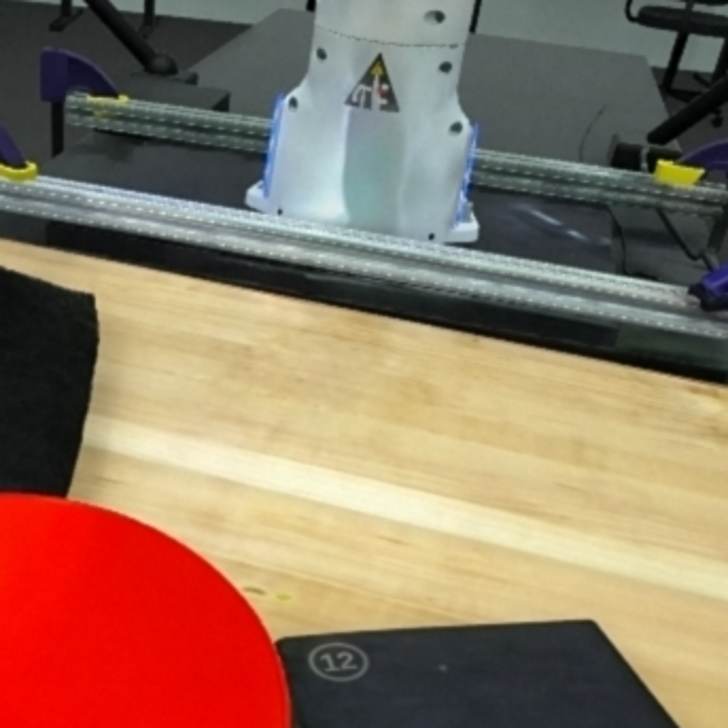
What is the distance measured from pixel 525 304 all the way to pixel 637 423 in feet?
0.820

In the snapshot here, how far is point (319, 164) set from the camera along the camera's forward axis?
0.796 m

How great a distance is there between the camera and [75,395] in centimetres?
43.1

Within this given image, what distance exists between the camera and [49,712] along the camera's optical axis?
0.905ft

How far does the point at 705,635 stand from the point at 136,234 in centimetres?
53.9

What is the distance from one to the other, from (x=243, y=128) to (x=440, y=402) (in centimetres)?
55.6

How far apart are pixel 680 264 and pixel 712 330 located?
0.216 m

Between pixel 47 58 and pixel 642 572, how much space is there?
2.618 feet

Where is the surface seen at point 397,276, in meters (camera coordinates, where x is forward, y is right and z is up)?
(0.780, 0.022, 0.061)

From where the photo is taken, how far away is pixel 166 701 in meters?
0.264

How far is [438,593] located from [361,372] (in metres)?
0.180

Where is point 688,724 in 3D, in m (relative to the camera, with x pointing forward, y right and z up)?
(0.348, 0.106, -0.120)

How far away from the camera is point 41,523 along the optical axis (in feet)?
0.865

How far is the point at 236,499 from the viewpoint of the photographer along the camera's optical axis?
42.3cm

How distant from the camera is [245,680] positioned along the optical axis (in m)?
0.237

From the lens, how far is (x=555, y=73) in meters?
1.663

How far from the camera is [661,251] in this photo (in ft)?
3.265

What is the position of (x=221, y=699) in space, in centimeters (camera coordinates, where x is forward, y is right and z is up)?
(24.7, -3.5, -8.3)
